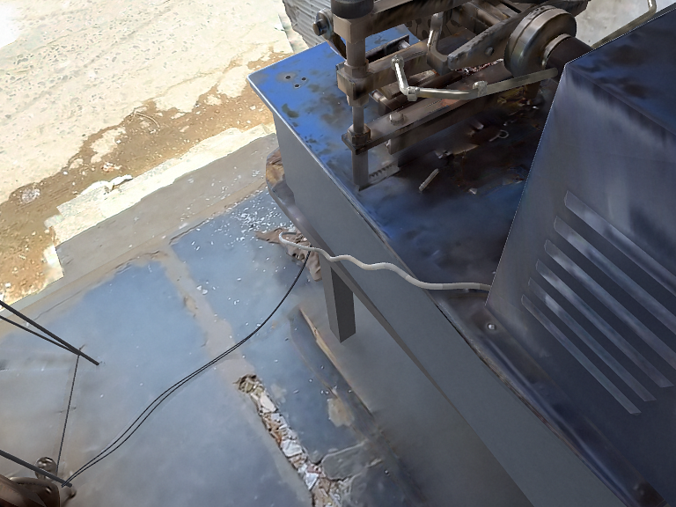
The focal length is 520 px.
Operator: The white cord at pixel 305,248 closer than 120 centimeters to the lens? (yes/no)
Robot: yes
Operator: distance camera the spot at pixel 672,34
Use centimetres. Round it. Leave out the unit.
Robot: 29
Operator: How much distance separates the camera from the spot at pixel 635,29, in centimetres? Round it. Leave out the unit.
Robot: 29
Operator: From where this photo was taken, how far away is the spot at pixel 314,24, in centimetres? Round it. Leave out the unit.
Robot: 48
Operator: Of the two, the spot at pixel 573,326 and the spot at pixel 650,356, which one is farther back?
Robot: spot at pixel 573,326
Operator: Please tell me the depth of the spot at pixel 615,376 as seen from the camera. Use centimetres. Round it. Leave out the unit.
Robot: 37
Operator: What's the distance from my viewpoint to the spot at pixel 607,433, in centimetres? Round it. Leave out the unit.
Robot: 41
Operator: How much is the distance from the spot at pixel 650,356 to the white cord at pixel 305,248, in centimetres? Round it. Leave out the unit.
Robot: 52
